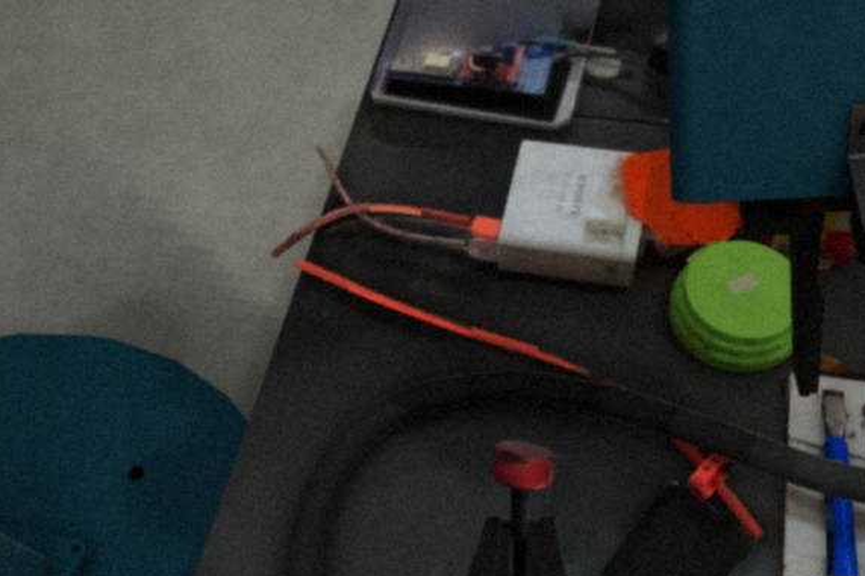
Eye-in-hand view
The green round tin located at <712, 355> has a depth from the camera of 454 millimeters.
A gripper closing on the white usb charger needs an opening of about 85 millimeters.
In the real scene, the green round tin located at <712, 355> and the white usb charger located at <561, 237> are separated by 116 millimeters, point to point.
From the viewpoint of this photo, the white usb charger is 476 millimeters away.
